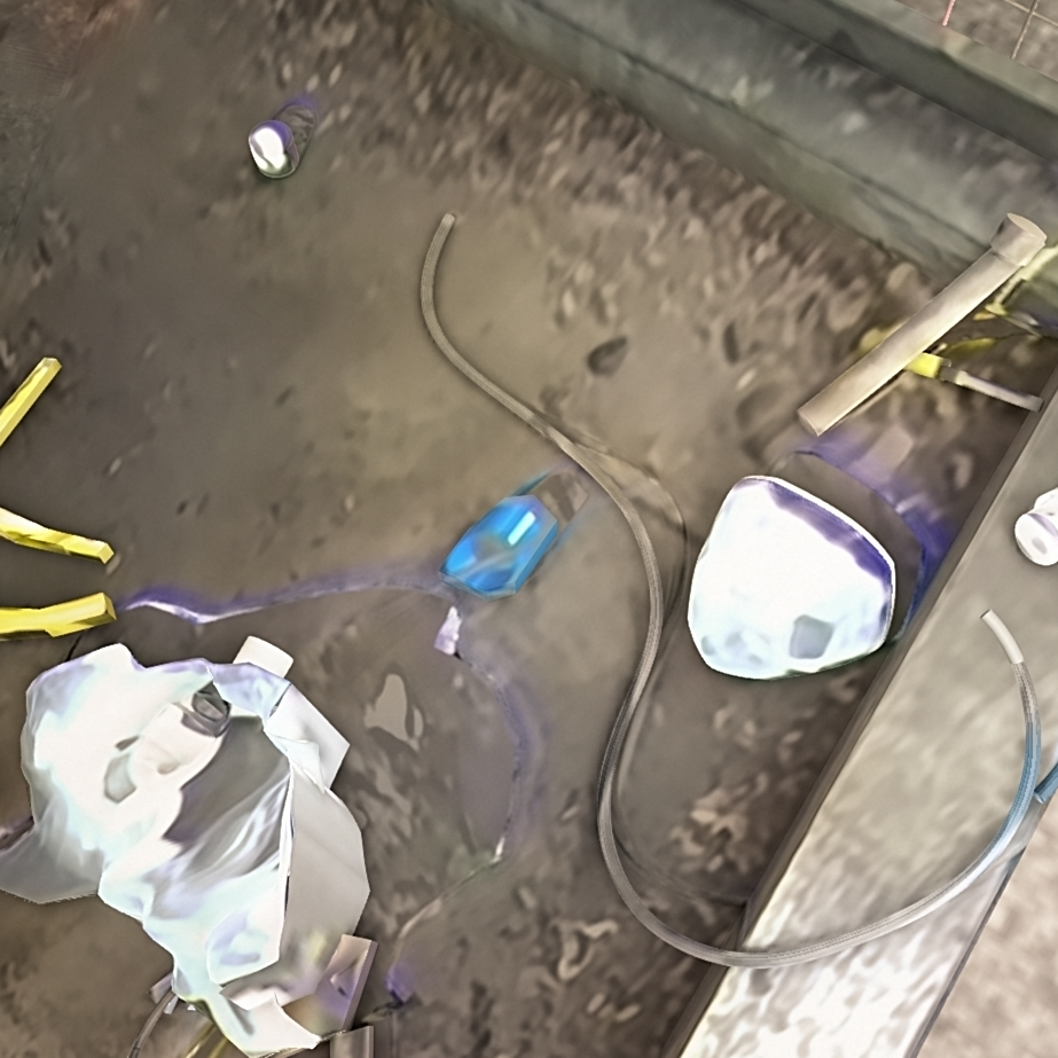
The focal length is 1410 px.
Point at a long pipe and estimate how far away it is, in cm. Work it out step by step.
Location: (939, 315)
Edge pixels: (810, 432), (1033, 224)
Size in the image = √((1033 - 810)² + (432 - 224)²) = 305 px
True size ≈ 20.9 cm
Depth = focal length · true size / size in the image = 1410 · 20.9 / 305 = 96.6 cm
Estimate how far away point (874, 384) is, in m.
1.006
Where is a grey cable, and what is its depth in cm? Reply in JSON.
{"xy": [432, 323], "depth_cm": 105.1}
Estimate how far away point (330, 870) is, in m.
0.828
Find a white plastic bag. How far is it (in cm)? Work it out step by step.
Location: (174, 752)
Edge pixels: (30, 794), (368, 895)
Size in the image = √((368 - 30)² + (895 - 794)²) = 353 px
True size ≈ 23.7 cm
Depth = focal length · true size / size in the image = 1410 · 23.7 / 353 = 94.7 cm
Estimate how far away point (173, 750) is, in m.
0.911
